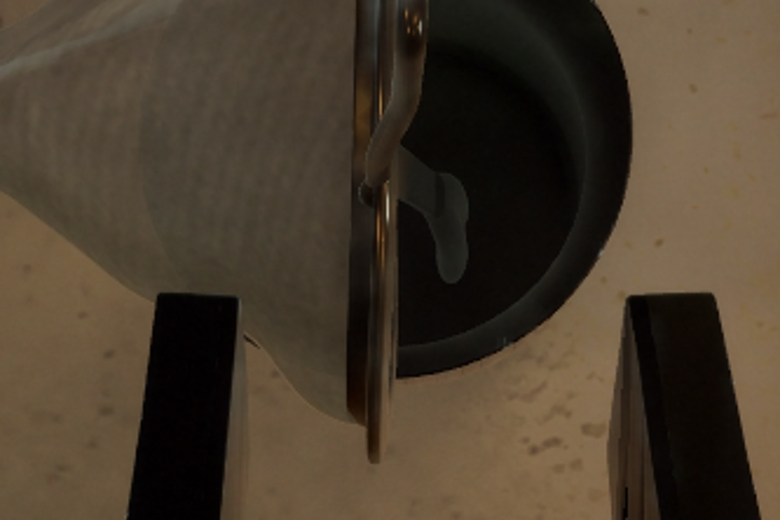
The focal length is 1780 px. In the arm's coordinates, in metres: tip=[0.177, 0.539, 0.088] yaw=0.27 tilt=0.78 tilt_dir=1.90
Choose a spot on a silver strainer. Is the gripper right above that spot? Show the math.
Silver strainer: pixel (298, 59)
Where the gripper would land: (448, 357)
Offset right in the image ≈ -0.018 m
Offset up in the image ≈ 0.037 m
Image right, in the arm's axes = (cos(yaw), sin(yaw)) = (cos(0.27), sin(0.27)) = (0.964, 0.267)
Image up, in the arm's axes = (-sin(yaw), cos(yaw)) = (-0.267, 0.964)
Move = offset right × image right + offset up × image up = -0.018 × (0.964, 0.267) + 0.037 × (-0.267, 0.964) = (-0.027, 0.031) m
New position = tip + move = (0.177, 0.539) + (-0.027, 0.031) = (0.150, 0.570) m
Length of the move = √((-0.027)² + 0.031²) = 0.041 m
Lined up (within 0.02 m)? 0.041 ≥ 0.02, so no
